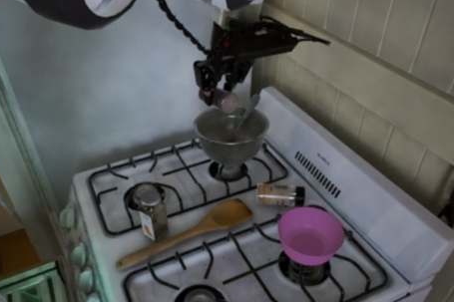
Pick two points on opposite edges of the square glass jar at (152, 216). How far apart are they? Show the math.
True size ≈ 5.2 cm
Edge pixels: (140, 219), (166, 214)
Apparent size = √((166 - 140)² + (219 - 214)²) = 26 px
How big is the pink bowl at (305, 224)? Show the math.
True size ≈ 12.0 cm
Edge pixels: (286, 211), (331, 256)
Apparent size = √((331 - 286)² + (256 - 211)²) = 64 px
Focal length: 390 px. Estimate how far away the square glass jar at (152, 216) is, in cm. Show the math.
Distance from the camera = focal length · true size / apparent size = 390 · 5.2 / 26 = 78.0 cm
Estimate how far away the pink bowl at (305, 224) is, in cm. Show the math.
Distance from the camera = focal length · true size / apparent size = 390 · 12.0 / 64 = 73.1 cm
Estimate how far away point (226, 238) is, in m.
0.805
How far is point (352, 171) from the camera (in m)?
0.811
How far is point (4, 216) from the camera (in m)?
2.011
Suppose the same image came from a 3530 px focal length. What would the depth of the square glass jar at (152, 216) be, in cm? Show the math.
Distance from the camera = focal length · true size / apparent size = 3530 · 5.2 / 26 = 706.0 cm
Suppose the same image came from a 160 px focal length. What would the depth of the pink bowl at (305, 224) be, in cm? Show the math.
Distance from the camera = focal length · true size / apparent size = 160 · 12.0 / 64 = 30.0 cm
